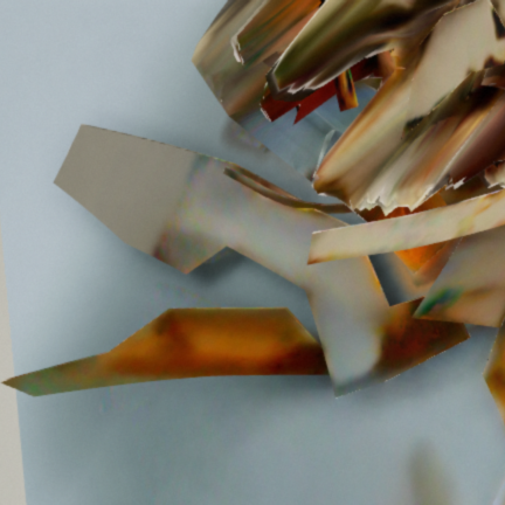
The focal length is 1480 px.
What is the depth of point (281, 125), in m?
0.445
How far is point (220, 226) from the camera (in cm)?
45.9
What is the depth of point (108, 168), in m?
0.494
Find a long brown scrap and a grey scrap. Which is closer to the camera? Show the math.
Long brown scrap: at (285, 337), depth ≈ 41.6 cm
Grey scrap: at (152, 189), depth ≈ 48.1 cm
Compare the depths: 41.6 < 48.1
Answer: long brown scrap
